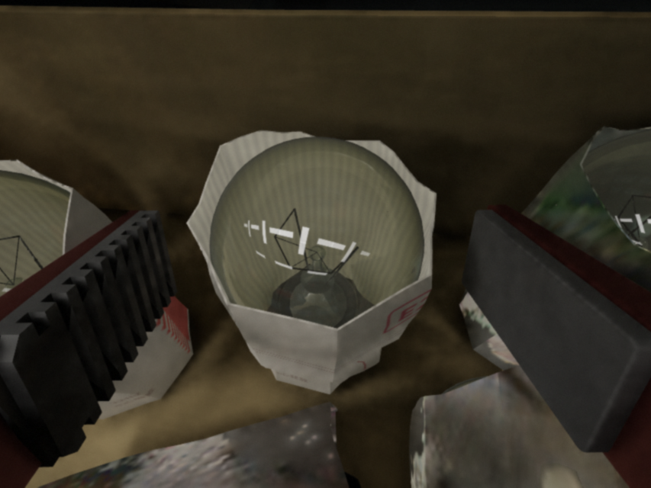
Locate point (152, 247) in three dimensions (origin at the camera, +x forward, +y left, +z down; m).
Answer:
(0.068, 0.034, 0.001)

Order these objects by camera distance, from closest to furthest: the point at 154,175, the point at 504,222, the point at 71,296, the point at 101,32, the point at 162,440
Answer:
the point at 71,296 → the point at 504,222 → the point at 101,32 → the point at 162,440 → the point at 154,175

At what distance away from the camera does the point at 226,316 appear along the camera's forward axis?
0.459ft

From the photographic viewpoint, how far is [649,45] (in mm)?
85

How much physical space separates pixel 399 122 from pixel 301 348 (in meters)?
0.077

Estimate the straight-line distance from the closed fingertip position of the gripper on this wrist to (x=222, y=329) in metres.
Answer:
0.079

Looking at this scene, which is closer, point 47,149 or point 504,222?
point 504,222

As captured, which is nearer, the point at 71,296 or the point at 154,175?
the point at 71,296

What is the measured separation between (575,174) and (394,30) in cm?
5.3

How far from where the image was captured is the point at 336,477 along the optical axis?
0.237ft

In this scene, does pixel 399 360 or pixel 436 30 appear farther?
pixel 399 360

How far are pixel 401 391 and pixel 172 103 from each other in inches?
4.95

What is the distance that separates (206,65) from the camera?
0.321 feet

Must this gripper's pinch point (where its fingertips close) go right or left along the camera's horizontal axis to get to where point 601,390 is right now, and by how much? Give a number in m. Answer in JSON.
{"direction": "right", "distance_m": 0.034}

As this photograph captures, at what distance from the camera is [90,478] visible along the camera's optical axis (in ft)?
0.264

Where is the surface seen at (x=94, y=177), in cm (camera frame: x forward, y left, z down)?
(14.6, 9.9, -2.8)

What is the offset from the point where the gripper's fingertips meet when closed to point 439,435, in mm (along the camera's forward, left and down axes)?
(10, -30, 46)

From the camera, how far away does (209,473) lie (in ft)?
0.251

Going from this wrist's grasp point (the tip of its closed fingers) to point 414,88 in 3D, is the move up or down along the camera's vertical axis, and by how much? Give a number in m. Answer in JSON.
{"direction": "up", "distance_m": 0.045}

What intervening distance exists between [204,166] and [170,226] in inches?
1.70

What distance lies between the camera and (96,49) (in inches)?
3.79

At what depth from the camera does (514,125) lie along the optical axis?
10.7 centimetres

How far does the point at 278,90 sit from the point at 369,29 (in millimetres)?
31

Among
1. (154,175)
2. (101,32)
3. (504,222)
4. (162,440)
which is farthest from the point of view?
(154,175)

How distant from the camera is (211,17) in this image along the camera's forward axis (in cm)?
8.6

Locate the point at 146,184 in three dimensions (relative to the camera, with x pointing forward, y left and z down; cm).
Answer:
(14.7, 7.7, -2.6)

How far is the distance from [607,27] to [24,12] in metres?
0.144
